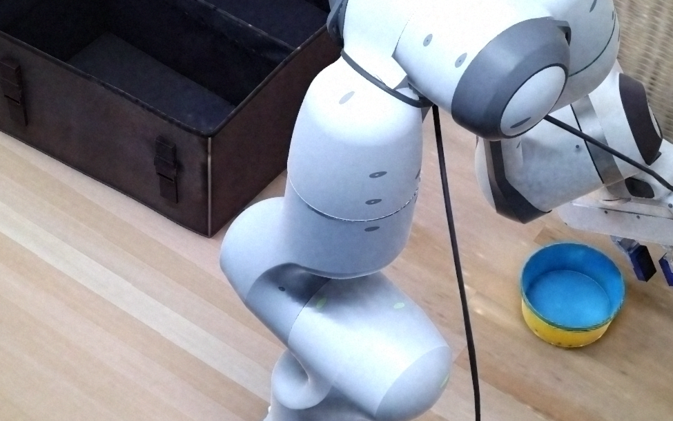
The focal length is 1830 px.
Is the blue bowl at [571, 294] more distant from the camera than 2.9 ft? yes
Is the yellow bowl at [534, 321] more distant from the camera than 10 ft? no
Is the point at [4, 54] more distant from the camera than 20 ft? no
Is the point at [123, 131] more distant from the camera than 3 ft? yes
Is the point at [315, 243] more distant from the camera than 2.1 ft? yes
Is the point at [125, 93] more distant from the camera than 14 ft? no
